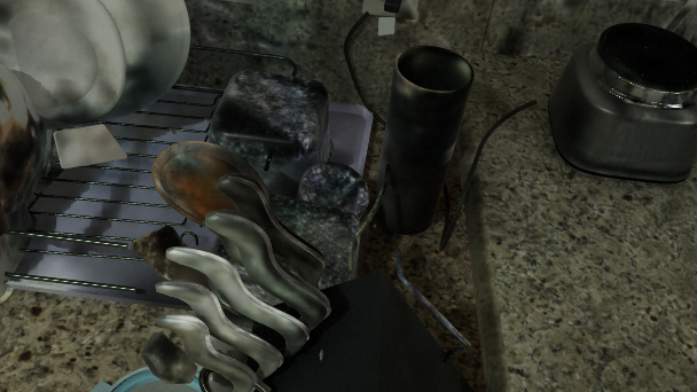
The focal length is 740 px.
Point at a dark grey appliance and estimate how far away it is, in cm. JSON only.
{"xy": [660, 101], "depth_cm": 79.8}
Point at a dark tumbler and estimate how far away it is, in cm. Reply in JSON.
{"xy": [420, 173], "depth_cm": 82.5}
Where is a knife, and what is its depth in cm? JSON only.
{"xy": [230, 287], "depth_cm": 49.3}
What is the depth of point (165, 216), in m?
0.865
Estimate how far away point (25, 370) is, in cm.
71.1
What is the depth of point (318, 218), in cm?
77.7
